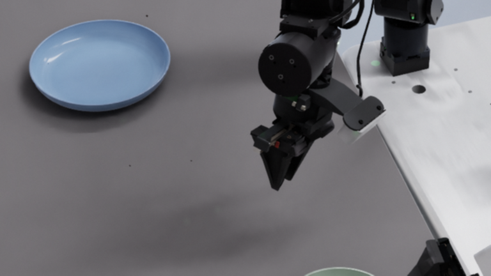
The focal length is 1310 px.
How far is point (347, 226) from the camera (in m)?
1.611
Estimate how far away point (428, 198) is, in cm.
164.4
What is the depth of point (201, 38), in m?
1.915
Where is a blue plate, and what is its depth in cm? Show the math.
Position in the image: (138, 53)
Edges: (30, 73), (170, 57)
Size in the image = sqrt((170 - 30)**2 + (73 - 57)**2) = 141 px
Actual size ~ 19.7 cm
Distance from the camera = focal length * actual size / size in the image = 1310 * 19.7 / 141 = 183.0 cm
